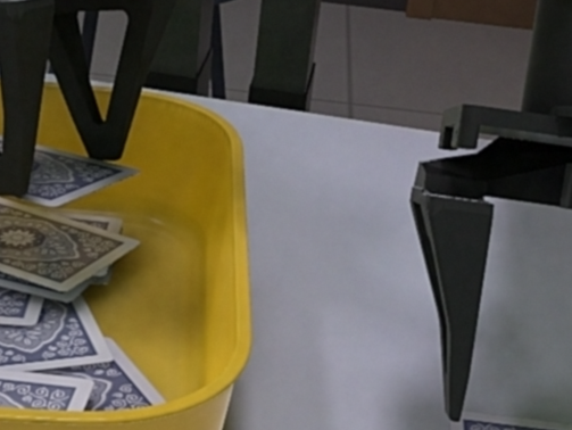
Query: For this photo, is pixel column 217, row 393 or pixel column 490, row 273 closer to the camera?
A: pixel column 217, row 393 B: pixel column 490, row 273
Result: A
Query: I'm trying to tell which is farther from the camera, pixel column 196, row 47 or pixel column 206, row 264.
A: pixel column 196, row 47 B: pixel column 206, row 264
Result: A
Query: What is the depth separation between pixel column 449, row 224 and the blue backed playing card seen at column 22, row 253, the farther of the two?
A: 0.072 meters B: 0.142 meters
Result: B
